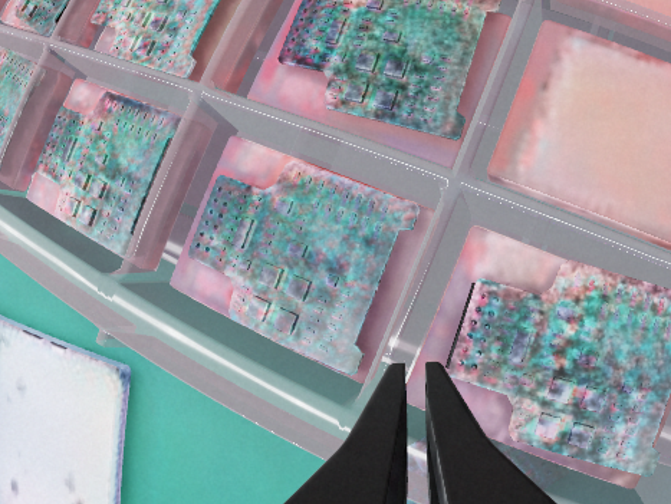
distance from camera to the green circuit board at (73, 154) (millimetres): 202
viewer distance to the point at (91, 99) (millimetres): 213
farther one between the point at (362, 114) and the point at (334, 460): point at (362, 114)
